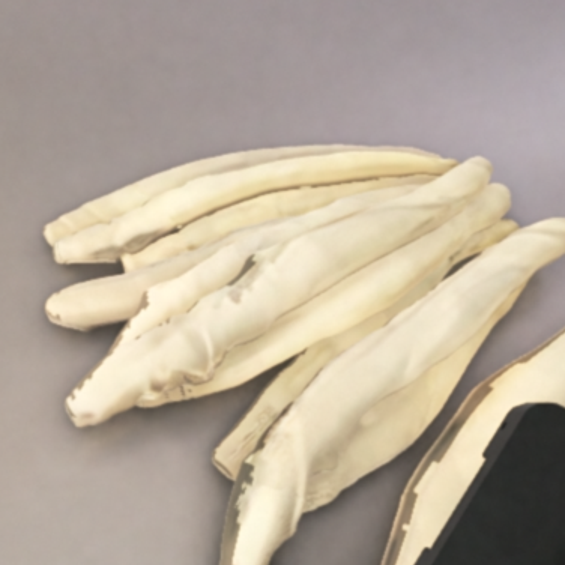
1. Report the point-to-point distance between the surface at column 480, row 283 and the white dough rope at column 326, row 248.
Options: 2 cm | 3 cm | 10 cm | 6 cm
10 cm
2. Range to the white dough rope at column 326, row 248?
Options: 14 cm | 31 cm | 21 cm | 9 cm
31 cm
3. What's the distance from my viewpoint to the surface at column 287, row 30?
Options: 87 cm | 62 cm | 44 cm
62 cm
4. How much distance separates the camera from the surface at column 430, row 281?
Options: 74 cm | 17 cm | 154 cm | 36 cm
36 cm
